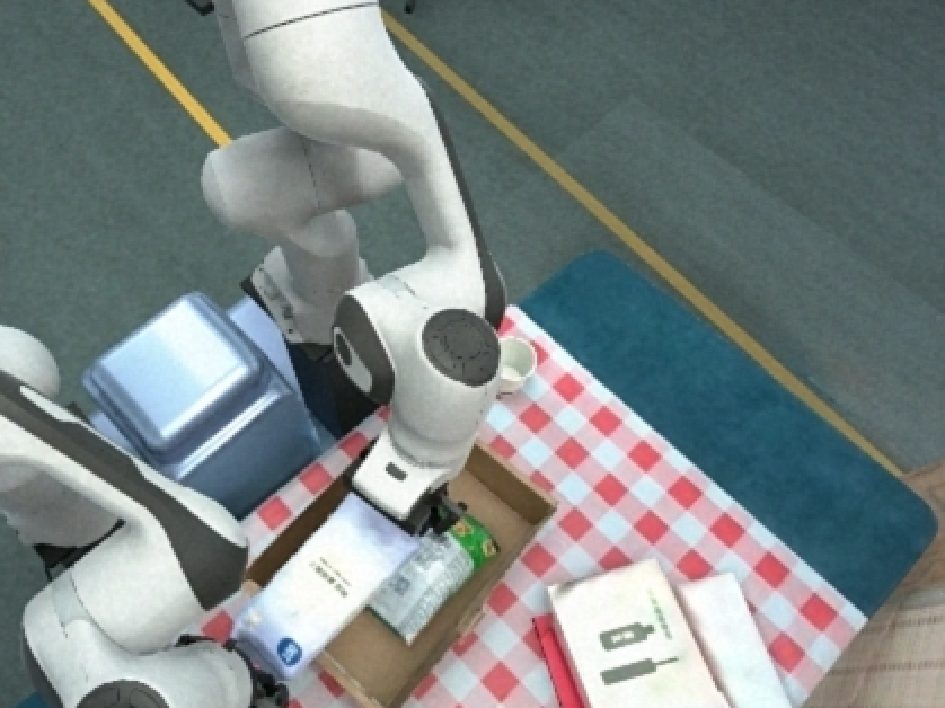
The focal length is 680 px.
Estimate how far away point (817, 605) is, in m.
0.99
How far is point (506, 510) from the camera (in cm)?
103.3
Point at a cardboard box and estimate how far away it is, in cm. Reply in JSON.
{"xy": [361, 643], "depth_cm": 96.0}
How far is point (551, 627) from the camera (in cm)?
96.0
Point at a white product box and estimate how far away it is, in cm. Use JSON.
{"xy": [637, 677], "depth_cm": 91.1}
